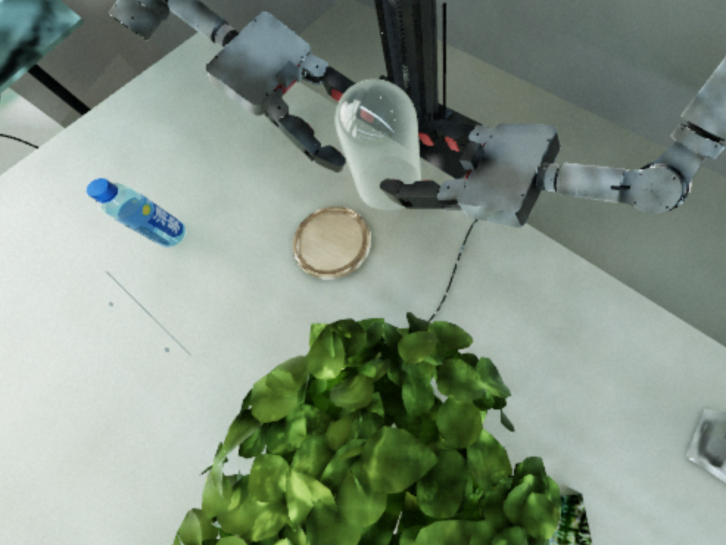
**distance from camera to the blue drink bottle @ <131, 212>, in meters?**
0.810 metres.

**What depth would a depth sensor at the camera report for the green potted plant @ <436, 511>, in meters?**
0.413 metres.

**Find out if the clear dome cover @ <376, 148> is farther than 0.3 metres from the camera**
Yes.

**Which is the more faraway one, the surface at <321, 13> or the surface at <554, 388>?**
The surface at <321, 13>.

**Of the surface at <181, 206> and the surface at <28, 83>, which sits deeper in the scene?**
The surface at <28, 83>.

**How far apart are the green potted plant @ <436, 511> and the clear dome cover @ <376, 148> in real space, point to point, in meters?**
0.527 metres.

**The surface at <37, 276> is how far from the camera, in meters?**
0.993 metres.

